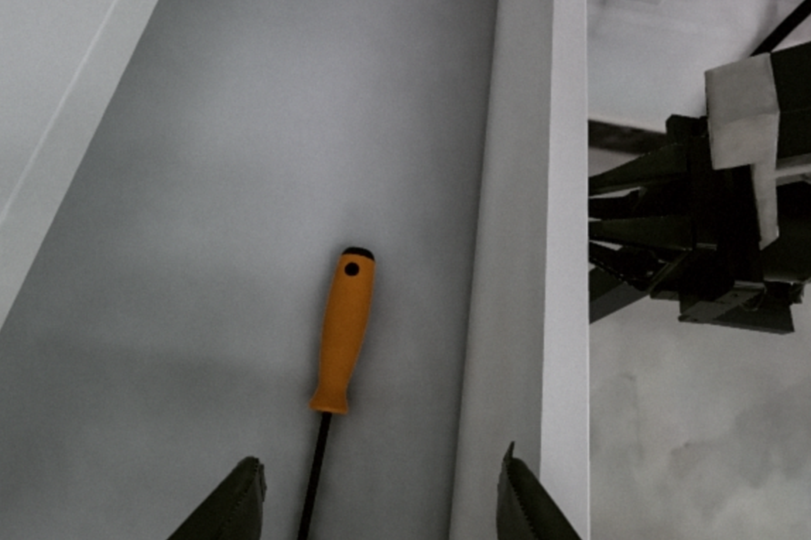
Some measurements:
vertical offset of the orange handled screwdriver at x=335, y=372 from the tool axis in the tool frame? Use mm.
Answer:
77 down
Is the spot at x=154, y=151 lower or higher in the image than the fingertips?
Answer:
higher
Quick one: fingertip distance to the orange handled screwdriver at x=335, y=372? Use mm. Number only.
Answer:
148
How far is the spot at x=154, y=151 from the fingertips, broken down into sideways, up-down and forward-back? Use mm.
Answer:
171 left, then 15 up, then 239 forward
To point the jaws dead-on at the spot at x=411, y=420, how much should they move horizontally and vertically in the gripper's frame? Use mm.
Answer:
4 right, then 112 down
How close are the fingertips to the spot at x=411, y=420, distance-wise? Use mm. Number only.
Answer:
164
